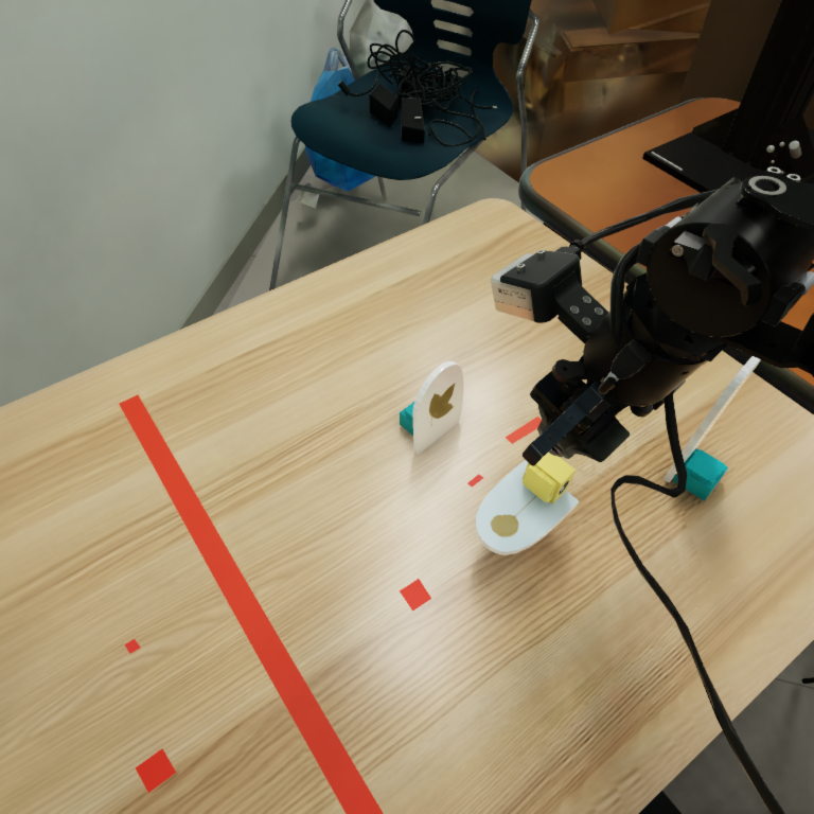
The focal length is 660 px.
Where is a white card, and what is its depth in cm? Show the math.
Position in the image: (536, 512)
Edges: (483, 544), (569, 465)
Size in the image = sqrt((569 - 483)^2 + (544 - 465)^2) = 117 px
True size ≈ 9.2 cm
Depth = focal length * true size / size in the image = 660 * 9.2 / 117 = 51.9 cm
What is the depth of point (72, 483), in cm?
59.2
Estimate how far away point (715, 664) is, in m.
0.493
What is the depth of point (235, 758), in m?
0.452
